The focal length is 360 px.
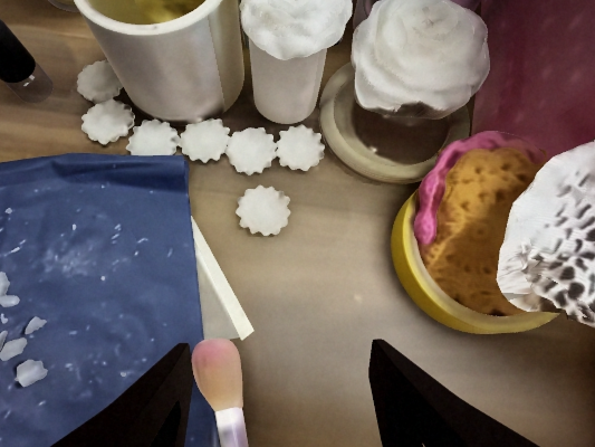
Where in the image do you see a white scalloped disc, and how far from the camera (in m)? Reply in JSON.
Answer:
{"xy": [264, 208], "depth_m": 0.206}

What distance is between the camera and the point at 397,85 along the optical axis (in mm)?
183

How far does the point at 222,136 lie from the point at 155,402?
0.174 m

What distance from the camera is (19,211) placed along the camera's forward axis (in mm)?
200

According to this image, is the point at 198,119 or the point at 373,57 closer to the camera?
the point at 373,57

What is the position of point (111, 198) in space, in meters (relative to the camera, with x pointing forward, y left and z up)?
(0.206, 0.110, 0.015)

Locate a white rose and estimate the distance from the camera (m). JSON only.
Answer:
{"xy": [421, 75], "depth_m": 0.179}

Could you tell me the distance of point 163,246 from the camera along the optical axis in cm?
19.9

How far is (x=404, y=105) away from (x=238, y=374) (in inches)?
6.20

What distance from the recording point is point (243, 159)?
21.6cm

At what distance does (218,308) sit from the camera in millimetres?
191

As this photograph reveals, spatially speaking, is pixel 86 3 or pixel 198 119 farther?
pixel 198 119

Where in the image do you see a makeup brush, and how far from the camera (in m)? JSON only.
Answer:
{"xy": [216, 376], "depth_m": 0.166}

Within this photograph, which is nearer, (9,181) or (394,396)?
(394,396)

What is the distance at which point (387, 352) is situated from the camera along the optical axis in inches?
3.66

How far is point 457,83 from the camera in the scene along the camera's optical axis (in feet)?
0.602

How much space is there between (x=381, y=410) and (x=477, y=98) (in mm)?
217

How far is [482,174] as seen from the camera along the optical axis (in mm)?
194

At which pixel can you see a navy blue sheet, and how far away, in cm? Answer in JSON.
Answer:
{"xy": [141, 234], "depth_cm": 20.0}

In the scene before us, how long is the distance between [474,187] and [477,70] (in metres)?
0.059

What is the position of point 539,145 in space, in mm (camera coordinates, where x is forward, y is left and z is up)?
(193, -124, 40)
